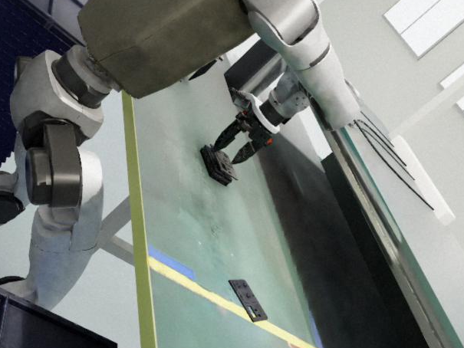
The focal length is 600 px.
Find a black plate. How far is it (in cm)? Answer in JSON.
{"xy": [239, 293], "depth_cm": 91.1}
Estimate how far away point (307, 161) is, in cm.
179.0
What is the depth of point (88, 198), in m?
0.93
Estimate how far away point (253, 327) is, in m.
0.89
